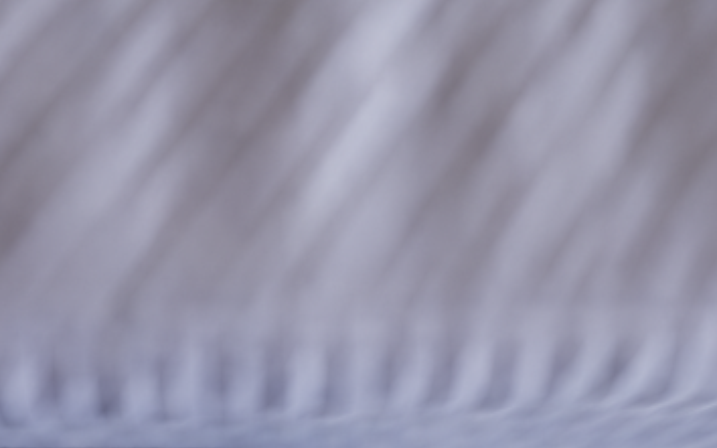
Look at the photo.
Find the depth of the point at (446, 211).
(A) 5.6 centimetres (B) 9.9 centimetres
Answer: (B)
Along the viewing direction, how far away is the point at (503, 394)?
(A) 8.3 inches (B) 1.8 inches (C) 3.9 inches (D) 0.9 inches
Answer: (C)
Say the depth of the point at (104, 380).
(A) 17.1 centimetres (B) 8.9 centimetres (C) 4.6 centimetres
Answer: (B)
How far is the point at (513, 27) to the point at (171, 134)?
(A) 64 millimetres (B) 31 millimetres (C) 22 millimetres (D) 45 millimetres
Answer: (D)
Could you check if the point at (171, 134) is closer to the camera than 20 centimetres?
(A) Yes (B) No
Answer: (A)
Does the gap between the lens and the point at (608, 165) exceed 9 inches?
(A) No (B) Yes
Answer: (A)
